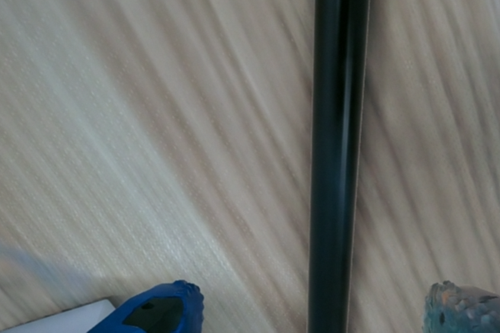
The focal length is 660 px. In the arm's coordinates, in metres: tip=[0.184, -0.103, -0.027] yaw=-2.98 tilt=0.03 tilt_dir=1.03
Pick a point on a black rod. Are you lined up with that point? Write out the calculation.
Black rod: pixel (334, 100)
Spot straight below the gripper: (308, 170)
Gap right in the picture ≈ 0.004 m
Gap up in the picture ≈ 0.025 m
Picture right, in the arm's axes = (cos(yaw), sin(yaw)) = (cos(-2.98), sin(-2.98)) = (-0.987, -0.161)
Picture up, in the arm's axes = (-sin(yaw), cos(yaw)) = (0.161, -0.987)
Move = gap right · picture right + gap up · picture up = 0.004 · (-0.987, -0.161) + 0.025 · (0.161, -0.987) = (0.000, -0.025) m
Goal = tip + move = (0.184, -0.103) + (0.000, -0.025) = (0.184, -0.128) m
Distance to move = √(0.000² + (-0.025)²) = 0.025 m
Lined up (within 0.02 m)? 0.025 ≥ 0.02, so no
